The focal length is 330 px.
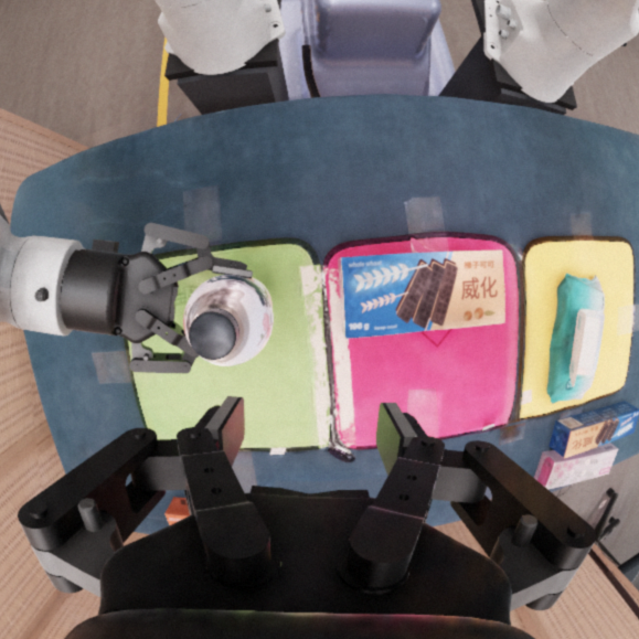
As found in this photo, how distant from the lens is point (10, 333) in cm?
63.2

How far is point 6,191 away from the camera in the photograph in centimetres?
58.3

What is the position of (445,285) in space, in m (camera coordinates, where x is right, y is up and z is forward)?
(0.147, 0.040, 0.370)

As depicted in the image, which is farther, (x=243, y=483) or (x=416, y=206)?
(x=243, y=483)

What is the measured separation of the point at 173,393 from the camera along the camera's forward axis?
448mm

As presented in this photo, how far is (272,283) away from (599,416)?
0.607 metres

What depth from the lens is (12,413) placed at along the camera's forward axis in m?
0.627

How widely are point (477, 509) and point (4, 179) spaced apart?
1.143 m

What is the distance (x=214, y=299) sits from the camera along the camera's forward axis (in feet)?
0.670

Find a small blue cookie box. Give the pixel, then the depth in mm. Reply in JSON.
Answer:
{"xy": [621, 414], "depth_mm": 415}

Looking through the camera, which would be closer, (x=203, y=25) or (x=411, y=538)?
(x=411, y=538)

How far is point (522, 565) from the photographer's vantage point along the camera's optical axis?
52 millimetres

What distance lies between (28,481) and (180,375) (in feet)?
2.635

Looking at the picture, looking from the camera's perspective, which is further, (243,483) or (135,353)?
(243,483)

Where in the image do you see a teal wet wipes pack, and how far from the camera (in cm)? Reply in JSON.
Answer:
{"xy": [589, 301], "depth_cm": 39.3}

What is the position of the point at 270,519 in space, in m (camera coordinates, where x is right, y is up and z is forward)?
(-0.011, -0.046, 0.066)

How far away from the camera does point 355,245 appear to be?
416mm

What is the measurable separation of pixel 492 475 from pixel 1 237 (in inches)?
13.21

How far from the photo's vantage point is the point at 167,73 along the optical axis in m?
0.362
